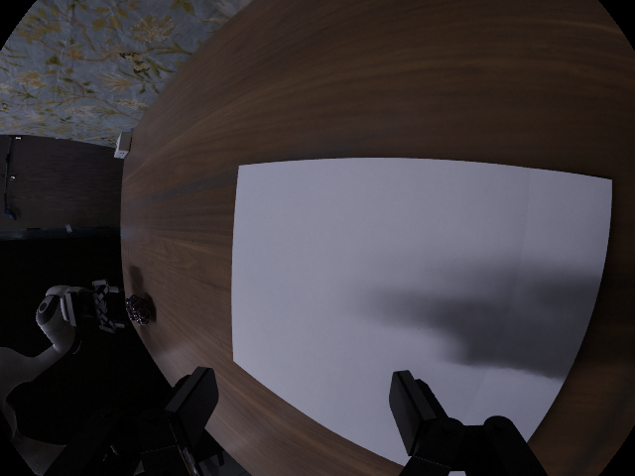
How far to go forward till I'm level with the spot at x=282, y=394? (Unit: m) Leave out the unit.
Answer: 0.094
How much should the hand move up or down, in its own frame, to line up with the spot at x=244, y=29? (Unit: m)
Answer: up by 0.331
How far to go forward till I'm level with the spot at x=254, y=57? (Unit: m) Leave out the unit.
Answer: 0.136
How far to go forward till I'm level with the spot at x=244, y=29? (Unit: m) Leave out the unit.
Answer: 0.157
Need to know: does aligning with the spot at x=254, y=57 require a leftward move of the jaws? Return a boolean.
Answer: true
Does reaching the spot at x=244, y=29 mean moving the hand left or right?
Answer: left
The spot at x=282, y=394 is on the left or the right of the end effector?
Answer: left
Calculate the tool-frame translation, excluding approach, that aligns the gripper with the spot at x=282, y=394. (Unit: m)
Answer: left by 0.027; down by 0.087
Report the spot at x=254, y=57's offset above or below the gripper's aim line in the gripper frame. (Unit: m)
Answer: up by 0.261
